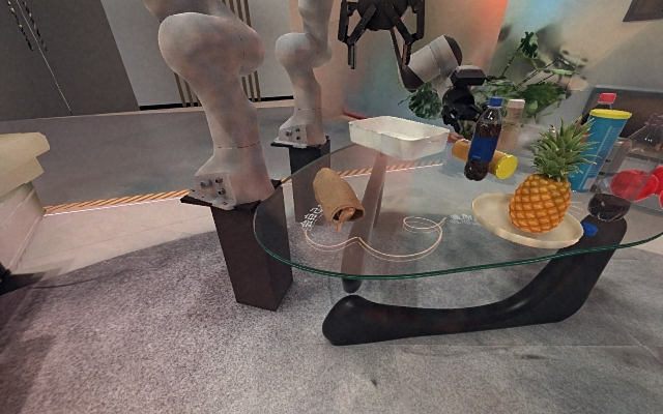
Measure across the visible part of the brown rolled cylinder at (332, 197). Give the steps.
Real size ~ 8.6 cm
Edges: (320, 205), (352, 187)
Size in the image = sqrt((352 - 320)**2 + (205 - 187)**2) = 37 px
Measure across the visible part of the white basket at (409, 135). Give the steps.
Real size ~ 37.8 cm
Edges: (349, 127), (444, 148)
Size in the image = sqrt((444 - 349)**2 + (148 - 127)**2) = 97 px
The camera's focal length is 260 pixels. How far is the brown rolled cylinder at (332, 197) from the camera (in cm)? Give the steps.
Depth = focal length * real size / size in the image = 260 * 8.6 / 37 = 60.4 cm
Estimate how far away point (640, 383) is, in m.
0.647
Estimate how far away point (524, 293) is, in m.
0.740
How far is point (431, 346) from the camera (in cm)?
73.0
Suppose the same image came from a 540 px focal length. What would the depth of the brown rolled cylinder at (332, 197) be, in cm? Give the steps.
Depth = focal length * real size / size in the image = 540 * 8.6 / 37 = 125.5 cm
